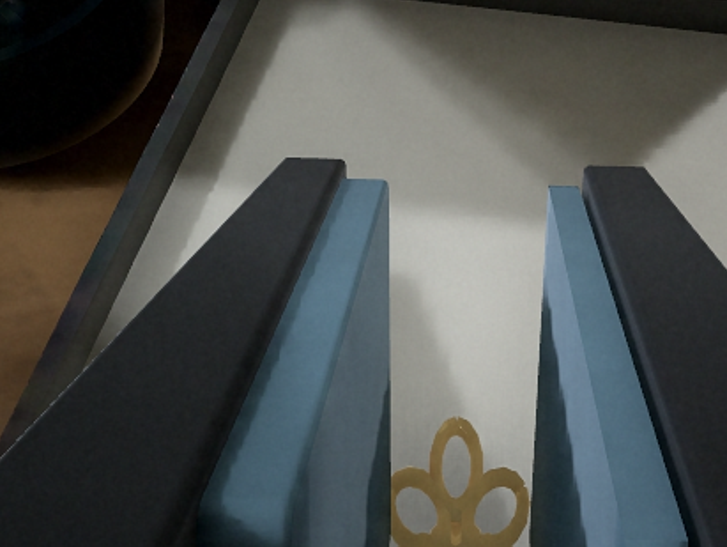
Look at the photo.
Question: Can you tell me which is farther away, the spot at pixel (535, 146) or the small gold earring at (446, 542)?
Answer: the spot at pixel (535, 146)

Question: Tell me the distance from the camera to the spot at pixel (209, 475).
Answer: 3.4 cm

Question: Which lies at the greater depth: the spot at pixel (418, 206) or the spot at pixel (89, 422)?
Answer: the spot at pixel (418, 206)

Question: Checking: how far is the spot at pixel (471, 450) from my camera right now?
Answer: 8.0 cm

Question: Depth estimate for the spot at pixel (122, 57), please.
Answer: 13.7 cm

